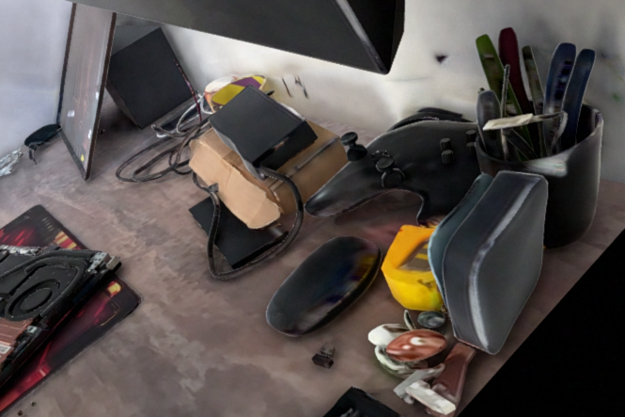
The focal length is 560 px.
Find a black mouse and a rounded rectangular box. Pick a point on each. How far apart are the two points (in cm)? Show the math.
Black mouse: pixel (341, 276), depth ≈ 44.9 cm
Rounded rectangular box: pixel (476, 256), depth ≈ 31.6 cm
Offset across the image ≈ 7.2 cm
Depth offset = 44.9 - 31.6 = 13.3 cm
Straight-line distance = sqrt(offset across the image^2 + depth offset^2) = sqrt(7.2^2 + 13.3^2) = 15.1 cm
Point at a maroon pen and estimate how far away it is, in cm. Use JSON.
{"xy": [512, 50], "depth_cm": 39.4}
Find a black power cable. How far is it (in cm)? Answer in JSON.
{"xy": [213, 188], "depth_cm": 64.6}
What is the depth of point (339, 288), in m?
0.441
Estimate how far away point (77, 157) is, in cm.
94.4
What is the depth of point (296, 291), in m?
0.451
